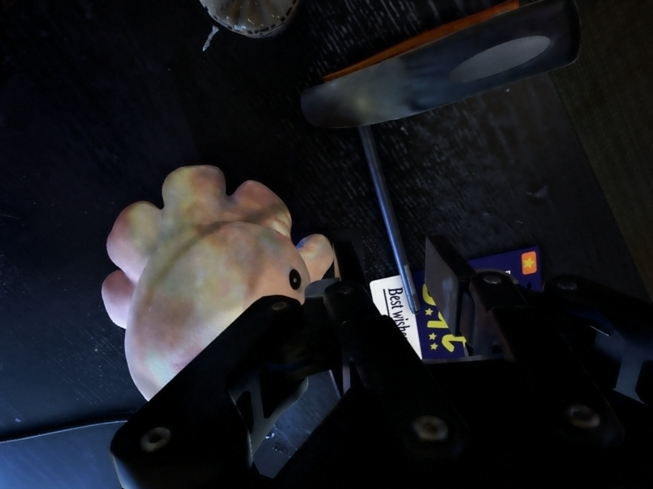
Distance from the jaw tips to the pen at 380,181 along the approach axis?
15.0 cm
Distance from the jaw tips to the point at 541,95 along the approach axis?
15.6 cm
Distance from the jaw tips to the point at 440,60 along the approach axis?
8.5 cm
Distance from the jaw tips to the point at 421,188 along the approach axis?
15.8 cm
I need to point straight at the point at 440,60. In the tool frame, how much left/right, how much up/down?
right by 3.9 cm, up by 7.0 cm
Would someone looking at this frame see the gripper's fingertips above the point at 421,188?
no
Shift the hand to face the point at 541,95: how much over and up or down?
right by 13.1 cm, up by 4.8 cm
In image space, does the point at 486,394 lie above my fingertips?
no
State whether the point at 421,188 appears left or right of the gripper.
right
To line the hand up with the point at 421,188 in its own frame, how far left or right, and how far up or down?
right by 5.5 cm, down by 1.6 cm
